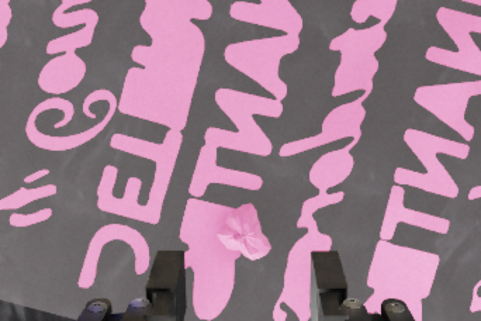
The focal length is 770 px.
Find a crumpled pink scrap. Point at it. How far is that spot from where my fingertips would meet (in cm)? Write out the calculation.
Where the fingertips would meet: pixel (248, 285), depth ≈ 21.1 cm
Crumpled pink scrap: pixel (251, 238), depth ≈ 23.6 cm
Forward = object depth - fingertip depth = 23.6 - 21.1 = 2.5 cm
Right of the fingertips ≈ 0.1 cm
Down from the fingertips ≈ -1.1 cm
Distance = √(forward² + right² + down²) = √(2.5² + 0.1² + (-1.1)²) = 2.7 cm
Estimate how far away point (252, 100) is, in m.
0.240
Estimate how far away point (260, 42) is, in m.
0.239
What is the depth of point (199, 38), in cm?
23.9
